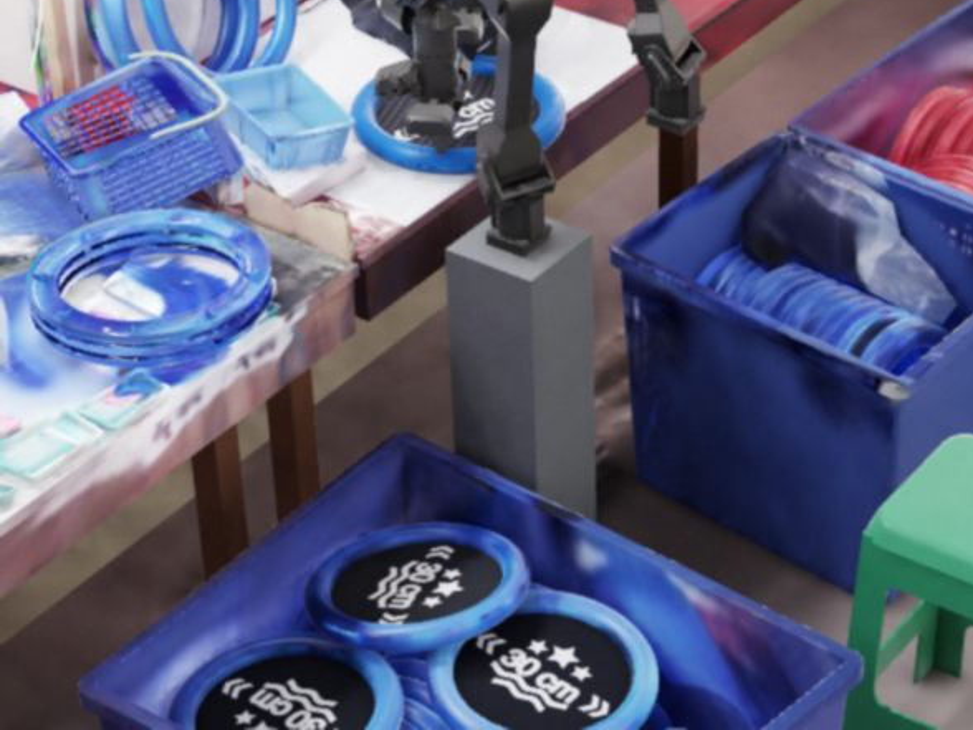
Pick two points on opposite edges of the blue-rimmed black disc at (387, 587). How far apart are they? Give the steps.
Physical span ≈ 30.1 cm
Edges: (304, 587), (527, 587)
Span in pixels = 527 - 304 = 223 px
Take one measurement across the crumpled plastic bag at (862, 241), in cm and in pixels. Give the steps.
Physical span ≈ 31.8 cm
Edges: (751, 199), (931, 267)
Span in pixels = √((931 - 751)² + (267 - 199)²) = 192 px
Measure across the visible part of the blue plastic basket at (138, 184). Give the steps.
Physical span ≈ 19.2 cm
Edges: (102, 77), (173, 201)
Span in pixels = √((173 - 102)² + (201 - 77)²) = 143 px
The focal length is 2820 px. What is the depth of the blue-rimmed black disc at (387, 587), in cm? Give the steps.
Distance from the camera = focal length × physical span / span in pixels = 2820 × 30.1 / 223 = 380.6 cm
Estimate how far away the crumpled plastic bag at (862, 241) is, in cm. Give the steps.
Distance from the camera = focal length × physical span / span in pixels = 2820 × 31.8 / 192 = 467.1 cm
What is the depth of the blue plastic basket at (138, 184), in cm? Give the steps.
Distance from the camera = focal length × physical span / span in pixels = 2820 × 19.2 / 143 = 378.6 cm
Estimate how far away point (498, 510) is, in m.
3.845
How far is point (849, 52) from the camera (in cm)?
571.8
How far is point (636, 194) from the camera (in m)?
5.266
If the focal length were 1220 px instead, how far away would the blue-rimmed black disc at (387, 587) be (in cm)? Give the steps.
Distance from the camera = focal length × physical span / span in pixels = 1220 × 30.1 / 223 = 164.7 cm
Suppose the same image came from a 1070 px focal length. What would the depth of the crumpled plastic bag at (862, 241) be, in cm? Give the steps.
Distance from the camera = focal length × physical span / span in pixels = 1070 × 31.8 / 192 = 177.2 cm
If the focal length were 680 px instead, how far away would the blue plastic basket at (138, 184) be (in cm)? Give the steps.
Distance from the camera = focal length × physical span / span in pixels = 680 × 19.2 / 143 = 91.3 cm
